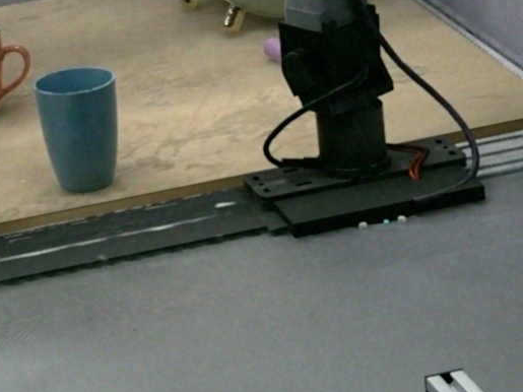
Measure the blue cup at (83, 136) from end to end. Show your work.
True size ≈ 12.3 cm
Edges: (71, 68), (94, 191)
Size in the image = sqrt((94 - 71)^2 + (191 - 68)^2) = 125 px
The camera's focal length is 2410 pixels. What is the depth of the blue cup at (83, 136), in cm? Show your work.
Distance from the camera = focal length * true size / size in the image = 2410 * 12.3 / 125 = 237.1 cm
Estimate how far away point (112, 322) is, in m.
2.017
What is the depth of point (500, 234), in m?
2.096
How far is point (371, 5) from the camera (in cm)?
218.3
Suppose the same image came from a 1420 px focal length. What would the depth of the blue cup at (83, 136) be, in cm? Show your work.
Distance from the camera = focal length * true size / size in the image = 1420 * 12.3 / 125 = 139.7 cm
